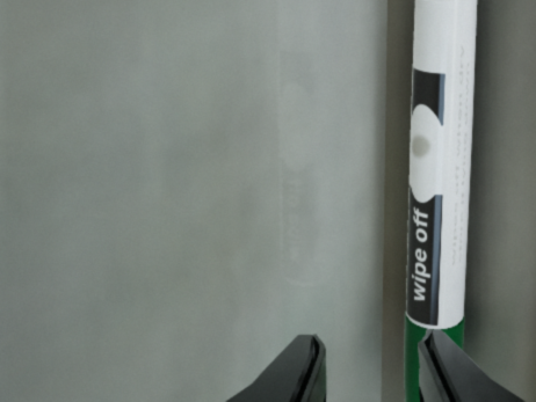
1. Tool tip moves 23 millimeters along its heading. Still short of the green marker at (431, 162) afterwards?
Yep
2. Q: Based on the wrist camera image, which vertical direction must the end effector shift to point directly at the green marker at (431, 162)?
Up
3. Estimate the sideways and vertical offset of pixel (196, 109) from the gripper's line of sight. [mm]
Left by 38 millimeters; up by 52 millimeters
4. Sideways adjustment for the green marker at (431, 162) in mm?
Right by 15 millimeters
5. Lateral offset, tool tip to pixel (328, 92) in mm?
Left by 12 millimeters
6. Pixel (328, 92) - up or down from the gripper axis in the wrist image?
Up
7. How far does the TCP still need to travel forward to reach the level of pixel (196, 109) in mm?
18 millimeters
